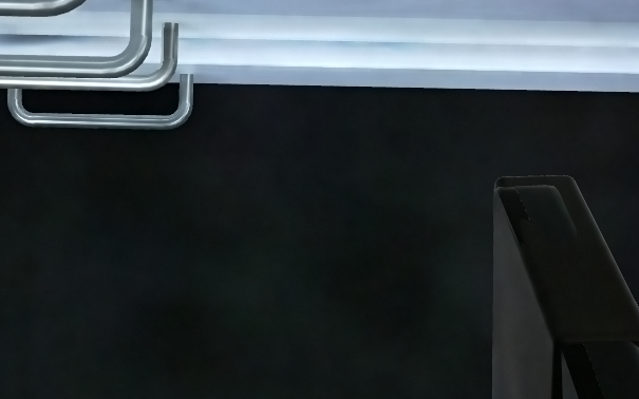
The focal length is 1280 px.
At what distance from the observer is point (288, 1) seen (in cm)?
49.3

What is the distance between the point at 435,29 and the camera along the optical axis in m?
0.617

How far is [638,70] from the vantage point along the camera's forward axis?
0.693 meters

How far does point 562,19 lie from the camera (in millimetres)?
536

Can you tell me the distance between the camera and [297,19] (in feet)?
1.928

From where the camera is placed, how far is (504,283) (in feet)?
0.324

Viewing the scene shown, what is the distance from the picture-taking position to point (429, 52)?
2.257 feet

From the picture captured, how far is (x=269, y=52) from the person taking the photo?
684mm

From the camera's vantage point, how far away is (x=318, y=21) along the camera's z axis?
0.595 metres
